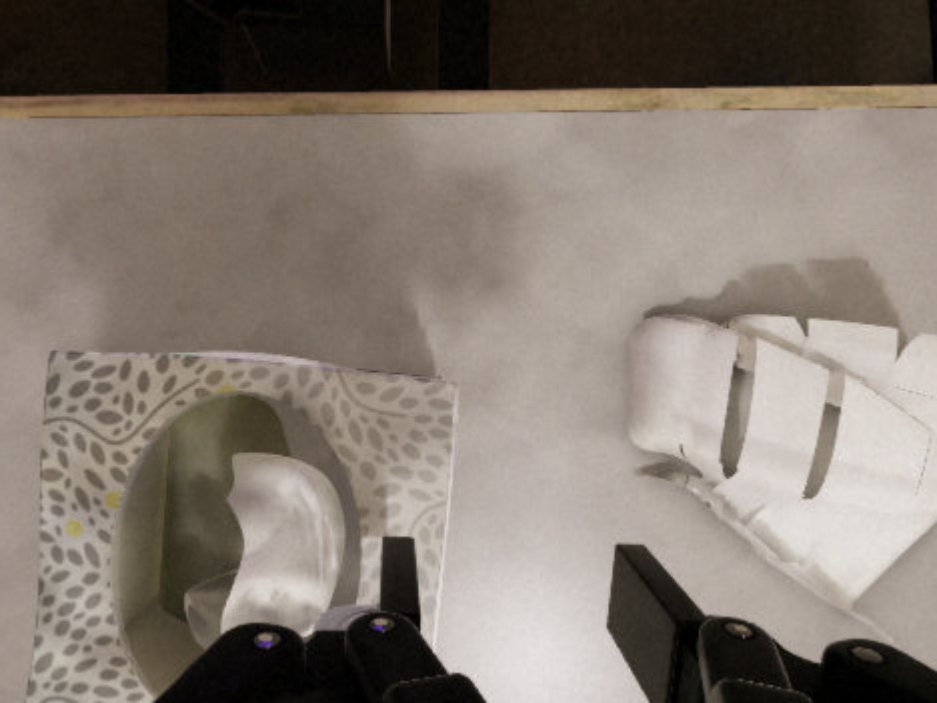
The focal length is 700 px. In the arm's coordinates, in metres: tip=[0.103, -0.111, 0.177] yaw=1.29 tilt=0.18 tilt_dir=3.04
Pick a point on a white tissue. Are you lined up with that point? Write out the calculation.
White tissue: at (679, 361)
Where the gripper would land: (464, 480)
Error right in the image ≈ 0.087 m
Error up in the image ≈ 0.057 m
Image right, in the arm's axes = (cos(yaw), sin(yaw)) = (cos(1.29), sin(1.29)) = (0.277, 0.961)
Image up, in the arm's axes = (-sin(yaw), cos(yaw)) = (-0.961, 0.277)
Move = error right × image right + error up × image up = 0.087 × (0.277, 0.961) + 0.057 × (-0.961, 0.277) = (-0.031, 0.099) m
Target = tip + move = (0.103, -0.111) + (-0.031, 0.099) = (0.072, -0.012) m
Distance to move = √((-0.031)² + 0.099²) = 0.104 m
Lined up (within 0.02 m)? 0.104 ≥ 0.02, so no
